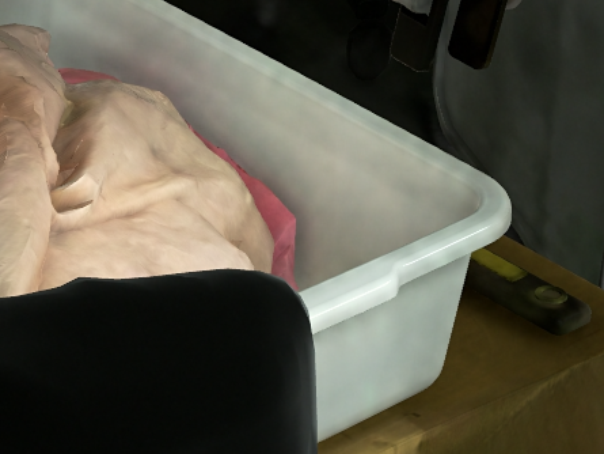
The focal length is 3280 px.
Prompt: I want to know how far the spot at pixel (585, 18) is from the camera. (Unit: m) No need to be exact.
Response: 3.3 m

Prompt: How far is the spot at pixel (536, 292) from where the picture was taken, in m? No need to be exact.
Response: 1.5 m

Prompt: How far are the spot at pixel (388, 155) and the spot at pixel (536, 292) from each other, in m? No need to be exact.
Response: 0.1 m

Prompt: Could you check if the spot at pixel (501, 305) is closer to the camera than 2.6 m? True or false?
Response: True

